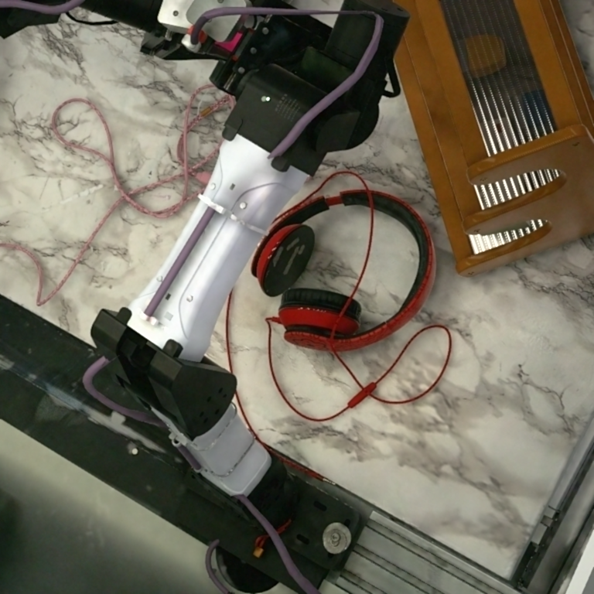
1. What's the depth of the red headphone cable at (363, 396) in this frame? A rough figure will do. Write numbers in words.
one hundred sixty-four centimetres
2. What's the camera's distance to the pink headphone cable at (206, 178)? A rough figure will do. Write numbers in words.
one hundred seventy-five centimetres
3. Is the separation between the spot at pixel (29, 477) and the camera under 90 centimetres?
no
